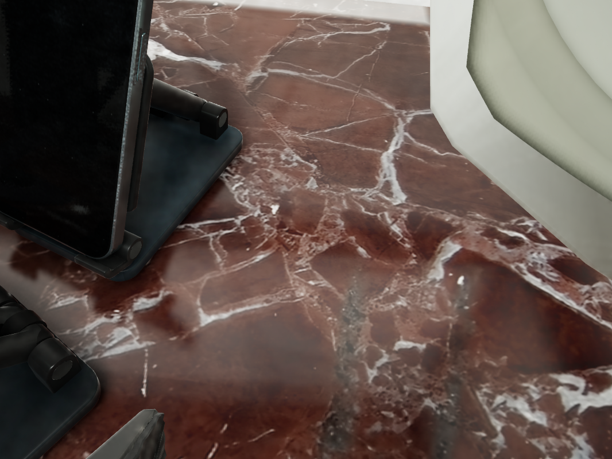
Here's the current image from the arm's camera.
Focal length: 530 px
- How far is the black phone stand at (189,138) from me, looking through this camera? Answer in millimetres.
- 298 mm
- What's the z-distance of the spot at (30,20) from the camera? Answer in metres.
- 0.191 m
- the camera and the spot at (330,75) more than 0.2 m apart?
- yes
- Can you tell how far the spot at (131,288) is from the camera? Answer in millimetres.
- 245 mm
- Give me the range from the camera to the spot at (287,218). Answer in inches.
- 11.1 in
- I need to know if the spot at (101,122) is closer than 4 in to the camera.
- no
